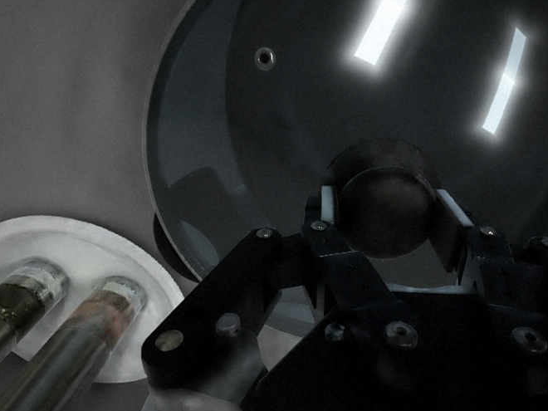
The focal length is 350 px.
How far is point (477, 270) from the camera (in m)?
0.099
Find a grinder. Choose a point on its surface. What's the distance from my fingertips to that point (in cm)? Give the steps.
Where the fingertips would meet: at (380, 203), depth ≈ 17.0 cm
Grinder: at (30, 284), depth ≈ 33.8 cm
Forward = object depth - fingertip depth = 33.8 - 17.0 = 16.8 cm
Right of the fingertips ≈ -30.6 cm
Down from the fingertips ≈ 8.0 cm
Distance = sqrt(forward^2 + right^2 + down^2) = sqrt(16.8^2 + (-30.6)^2 + 8.0^2) = 35.8 cm
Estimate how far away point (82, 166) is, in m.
0.321
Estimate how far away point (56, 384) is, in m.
0.265
